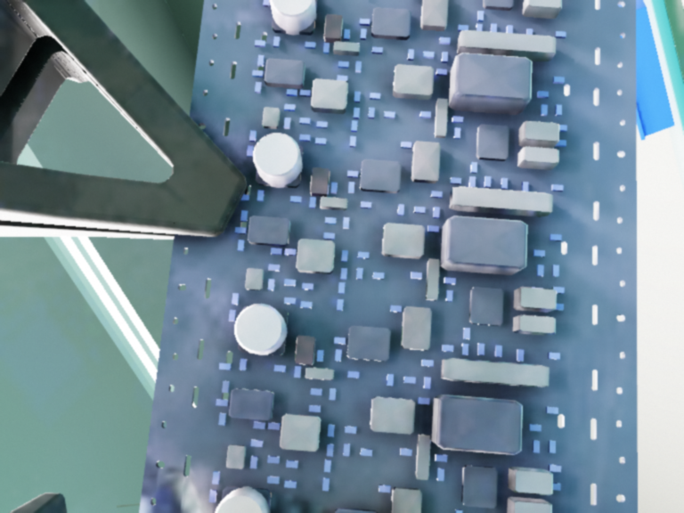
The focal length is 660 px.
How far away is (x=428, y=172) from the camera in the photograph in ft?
0.488

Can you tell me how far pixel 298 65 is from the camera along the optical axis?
0.503ft

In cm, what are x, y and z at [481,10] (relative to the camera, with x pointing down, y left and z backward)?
(-5.9, -3.3, -15.8)

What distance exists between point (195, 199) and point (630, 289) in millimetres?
97

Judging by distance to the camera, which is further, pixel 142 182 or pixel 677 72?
pixel 677 72

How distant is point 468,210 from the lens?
5.85 inches

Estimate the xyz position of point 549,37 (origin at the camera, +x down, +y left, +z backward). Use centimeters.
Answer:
(-5.0, -4.8, -15.3)

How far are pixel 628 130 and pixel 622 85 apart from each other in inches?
0.44

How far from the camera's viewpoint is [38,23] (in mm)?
148

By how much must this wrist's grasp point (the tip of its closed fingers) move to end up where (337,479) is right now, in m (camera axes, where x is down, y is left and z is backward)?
(0.003, 0.002, -0.034)

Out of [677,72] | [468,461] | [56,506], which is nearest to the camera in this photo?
[56,506]

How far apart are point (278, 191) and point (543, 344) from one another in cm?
6.7

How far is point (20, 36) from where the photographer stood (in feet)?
0.486

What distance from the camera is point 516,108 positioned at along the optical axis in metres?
0.150

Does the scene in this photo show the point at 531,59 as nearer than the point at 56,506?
No

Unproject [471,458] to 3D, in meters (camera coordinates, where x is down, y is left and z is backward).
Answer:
(0.042, -0.027, -0.140)

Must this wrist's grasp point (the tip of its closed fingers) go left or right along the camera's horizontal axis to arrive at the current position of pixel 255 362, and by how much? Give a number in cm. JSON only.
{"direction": "left", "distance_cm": 2.0}

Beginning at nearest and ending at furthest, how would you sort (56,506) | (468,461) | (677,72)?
(56,506), (468,461), (677,72)

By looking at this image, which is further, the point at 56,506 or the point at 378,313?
the point at 378,313

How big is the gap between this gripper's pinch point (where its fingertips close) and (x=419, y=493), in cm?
3.5

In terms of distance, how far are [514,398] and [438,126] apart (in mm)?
63

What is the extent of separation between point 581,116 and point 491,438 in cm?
7.6

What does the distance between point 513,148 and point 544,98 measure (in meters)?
0.014

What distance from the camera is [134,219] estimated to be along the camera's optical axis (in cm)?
14.2

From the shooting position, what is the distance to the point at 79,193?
0.140m

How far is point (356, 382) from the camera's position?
0.143 metres
